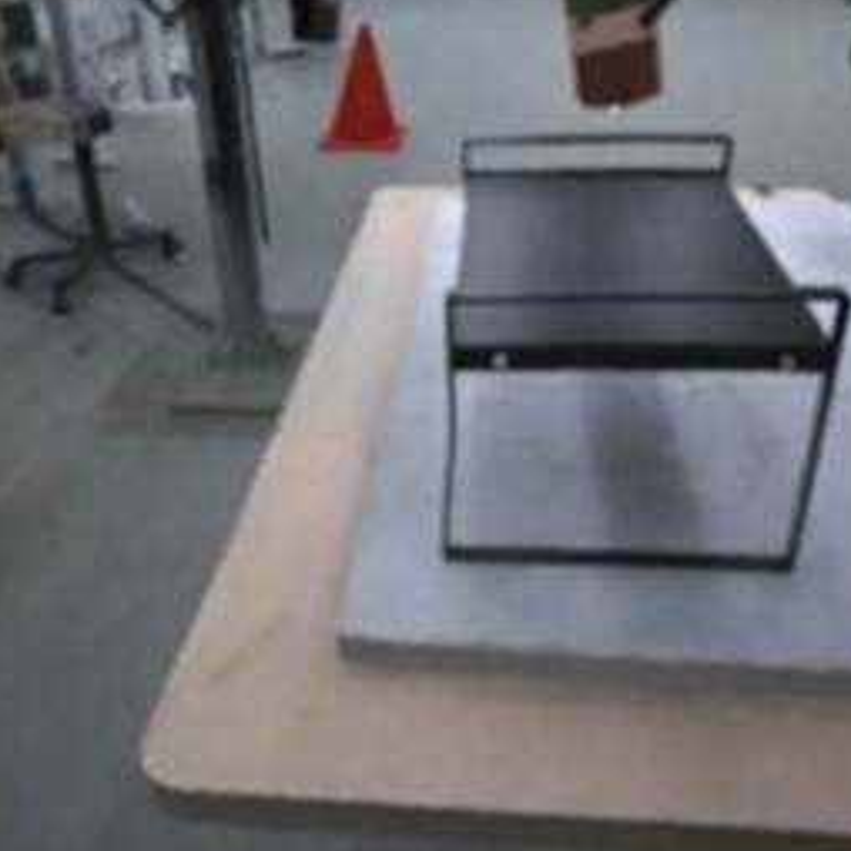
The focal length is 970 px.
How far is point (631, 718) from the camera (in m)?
0.514
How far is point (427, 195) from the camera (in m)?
1.310
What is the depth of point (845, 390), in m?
0.778
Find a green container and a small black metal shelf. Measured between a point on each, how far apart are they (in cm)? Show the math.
Green container: at (601, 68), depth ≈ 76.3 cm
Small black metal shelf: at (527, 263), depth ≈ 62.9 cm
Gap in the image plane ≈ 18.9 cm
Depth gap = 76.3 - 62.9 = 13.4 cm
Distance = sqrt(gap in the image plane^2 + depth gap^2) = sqrt(18.9^2 + 13.4^2) = 23.2 cm
